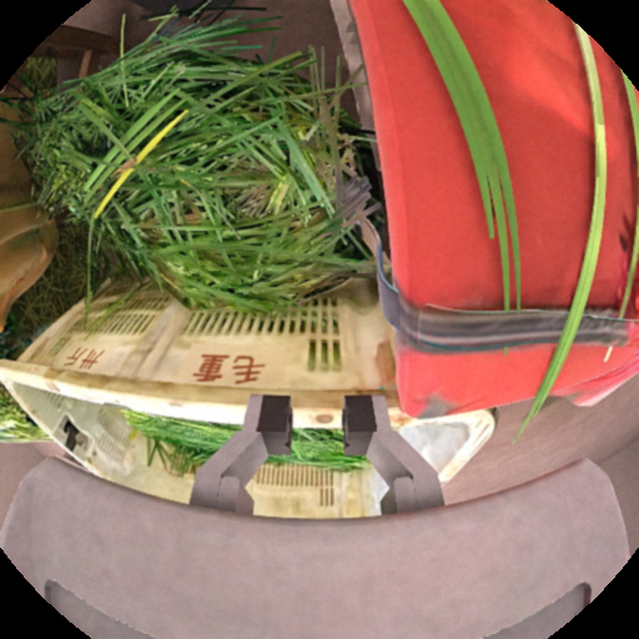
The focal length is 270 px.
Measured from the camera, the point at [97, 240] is 22.9 centimeters away.
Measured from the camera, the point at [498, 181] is 6.4 centimeters away.
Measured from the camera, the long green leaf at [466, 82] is 4.7 centimeters away.
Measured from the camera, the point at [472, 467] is 105.1 centimeters away.
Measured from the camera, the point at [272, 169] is 20.1 centimeters away.
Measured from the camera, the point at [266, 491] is 49.2 centimeters away.
